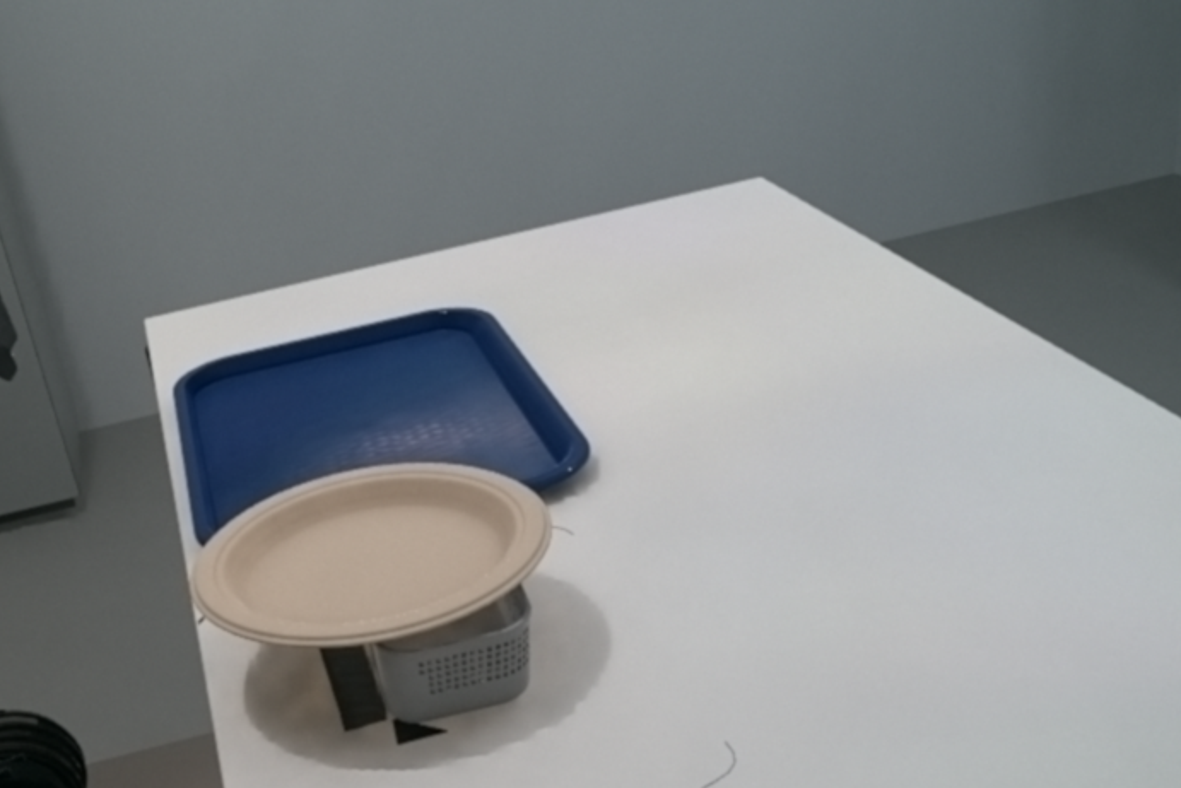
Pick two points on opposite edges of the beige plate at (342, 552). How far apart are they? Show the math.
True size ~ 22.3 cm
Edge pixels: (189, 591), (550, 519)
Apparent size = sqrt((550 - 189)**2 + (591 - 519)**2) = 368 px
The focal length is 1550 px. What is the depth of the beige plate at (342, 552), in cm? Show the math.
Distance from the camera = focal length * true size / apparent size = 1550 * 22.3 / 368 = 93.9 cm
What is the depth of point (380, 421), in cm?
131.3
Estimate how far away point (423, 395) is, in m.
1.346
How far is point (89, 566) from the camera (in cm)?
287.7
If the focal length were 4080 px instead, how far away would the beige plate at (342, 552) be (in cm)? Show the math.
Distance from the camera = focal length * true size / apparent size = 4080 * 22.3 / 368 = 247.2 cm
